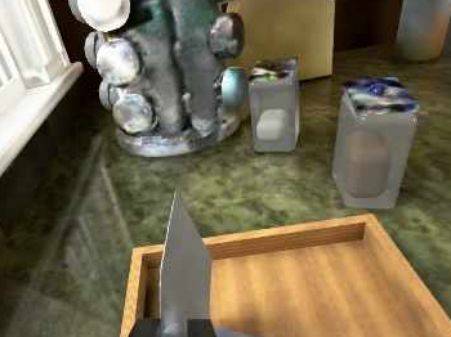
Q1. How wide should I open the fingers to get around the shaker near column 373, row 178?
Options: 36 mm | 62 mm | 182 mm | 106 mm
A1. 62 mm

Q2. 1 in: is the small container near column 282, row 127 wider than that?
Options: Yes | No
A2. Yes

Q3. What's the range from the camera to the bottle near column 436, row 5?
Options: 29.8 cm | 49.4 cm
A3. 49.4 cm

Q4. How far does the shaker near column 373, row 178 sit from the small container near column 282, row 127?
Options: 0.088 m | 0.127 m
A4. 0.127 m

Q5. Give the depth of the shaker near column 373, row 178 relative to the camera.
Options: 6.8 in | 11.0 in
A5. 11.0 in

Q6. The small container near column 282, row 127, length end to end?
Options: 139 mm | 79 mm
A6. 79 mm

